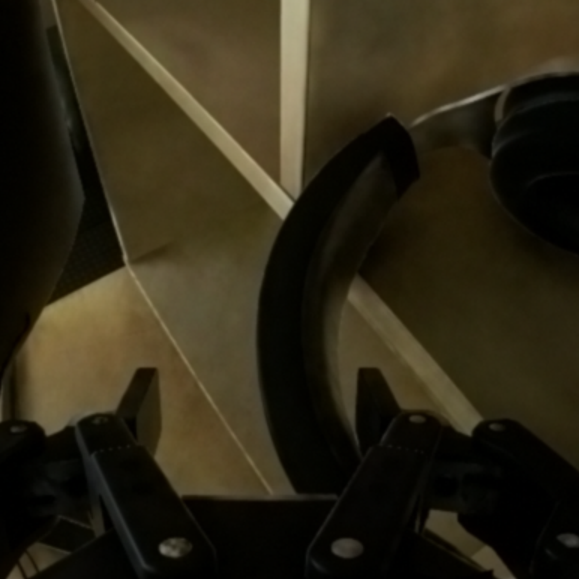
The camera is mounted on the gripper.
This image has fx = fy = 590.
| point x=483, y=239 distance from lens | 24.9cm |
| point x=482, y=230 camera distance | 25.2cm |
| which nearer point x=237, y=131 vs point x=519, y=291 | point x=519, y=291 |
